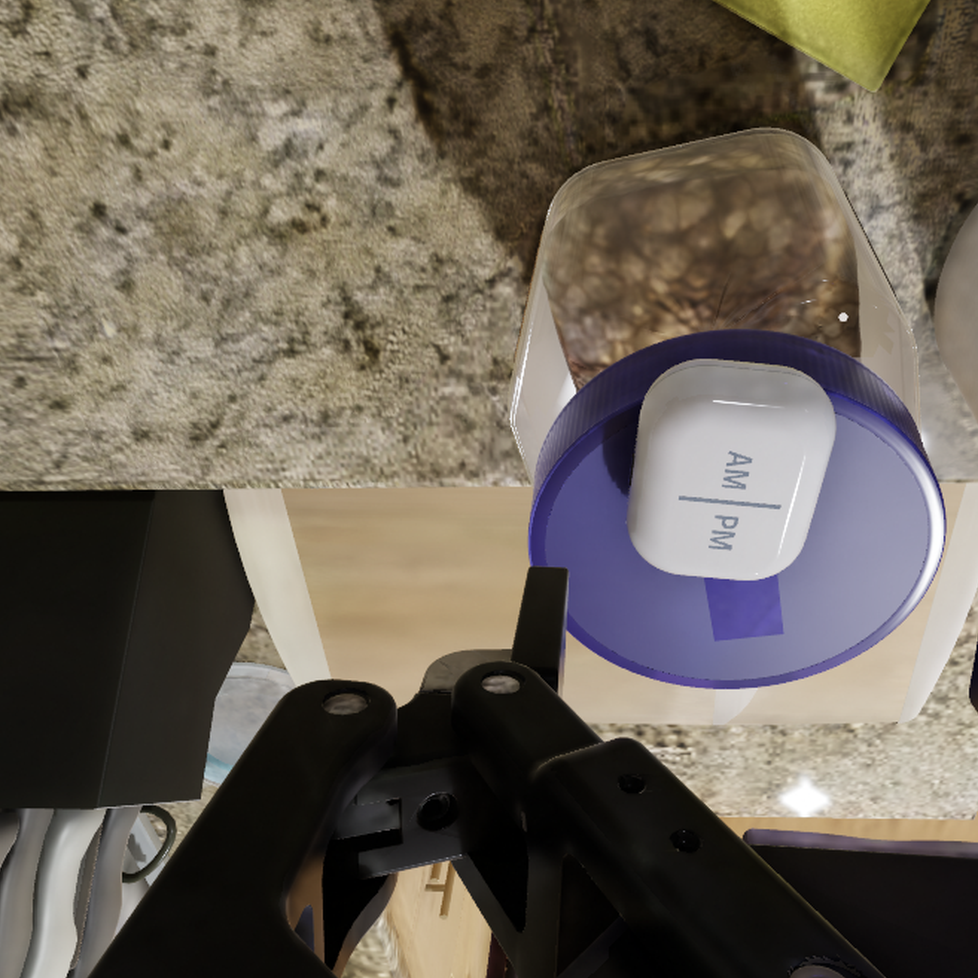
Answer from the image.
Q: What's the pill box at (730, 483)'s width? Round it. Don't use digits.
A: Four centimetres.
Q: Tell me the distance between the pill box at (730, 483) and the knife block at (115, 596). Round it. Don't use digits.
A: Forty-two centimetres.
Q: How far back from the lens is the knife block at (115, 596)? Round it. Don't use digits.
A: Fifty centimetres.
